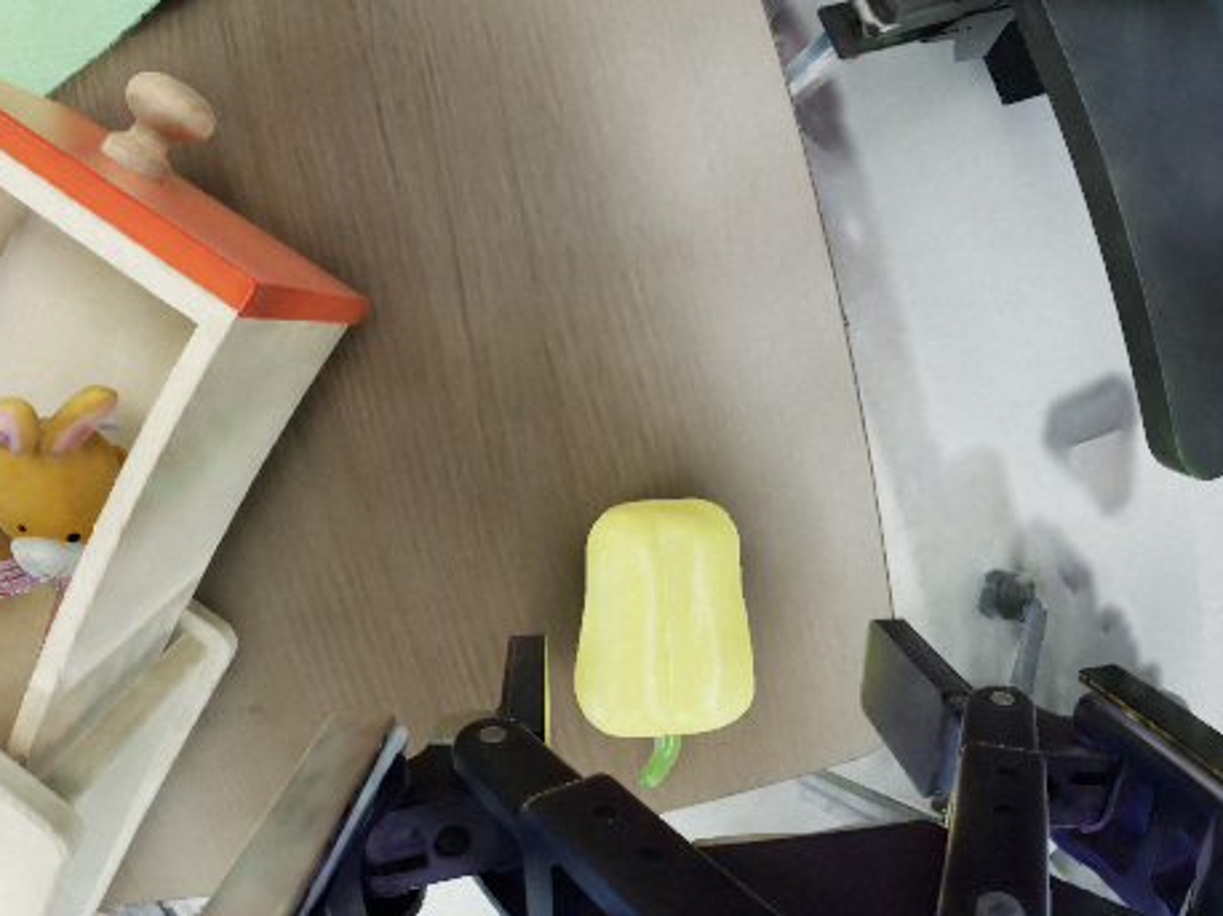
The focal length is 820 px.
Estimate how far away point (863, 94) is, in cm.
83.5
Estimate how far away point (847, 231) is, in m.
0.88
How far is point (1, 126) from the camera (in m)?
0.10
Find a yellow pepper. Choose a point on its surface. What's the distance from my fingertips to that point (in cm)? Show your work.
Where the fingertips would meet: at (705, 655), depth: about 17.1 cm
Yellow pepper: at (647, 604), depth: about 19.0 cm
Forward = object depth - fingertip depth = 19.0 - 17.1 = 1.9 cm
Right of the fingertips: about -1.1 cm
Down from the fingertips: about -0.9 cm
Straight-line distance = sqrt(forward^2 + right^2 + down^2) = sqrt(1.9^2 + (-1.1)^2 + (-0.9)^2) = 2.4 cm
